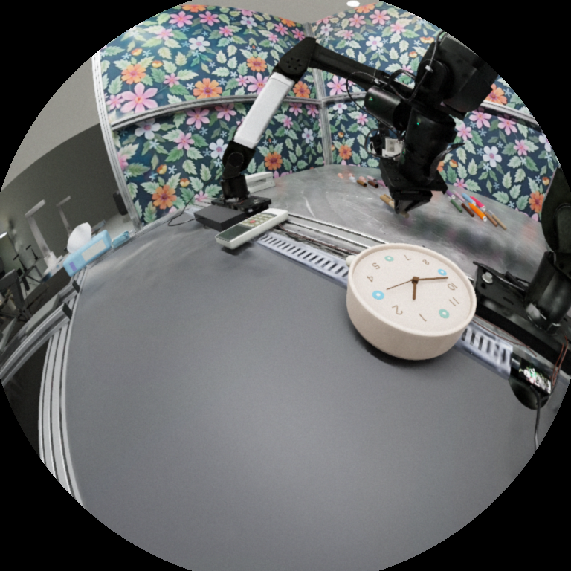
[request] what is distance of pixel 358,321 to the camera
(in meters) A rough figure will do.
[reply] 0.16
[request] what is distance of the tissue pack at 84,244 to the camera
(in meters) A rough figure will do.
[reply] 0.44
[request] what is distance of the white remote control at 231,239 to the camera
(in meters) A rough figure will do.
[reply] 0.31
